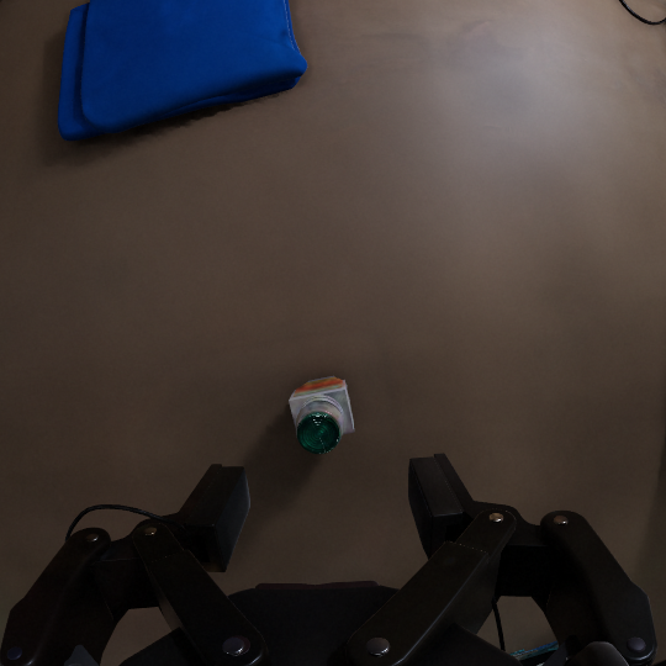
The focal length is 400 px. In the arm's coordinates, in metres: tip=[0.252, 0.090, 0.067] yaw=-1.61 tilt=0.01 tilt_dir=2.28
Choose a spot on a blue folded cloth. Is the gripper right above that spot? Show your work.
Blue folded cloth: pixel (164, 52)
Spot straight below the gripper: (331, 434)
Error right in the image ≈ -0.117 m
Error up in the image ≈ 0.279 m
Image right, in the arm's axes = (cos(yaw), sin(yaw)) = (cos(-1.61), sin(-1.61)) = (-0.039, -0.999)
Image up, in the arm's axes = (-sin(yaw), cos(yaw)) = (0.999, -0.039)
Move = error right × image right + error up × image up = -0.117 × (-0.039, -0.999) + 0.279 × (0.999, -0.039) = (0.283, 0.106) m
New position = tip + move = (0.252, 0.090) + (0.283, 0.106) = (0.535, 0.196) m
Length of the move = √(0.283² + 0.106²) = 0.302 m
Lined up (within 0.02 m)? 0.302 ≥ 0.02, so no
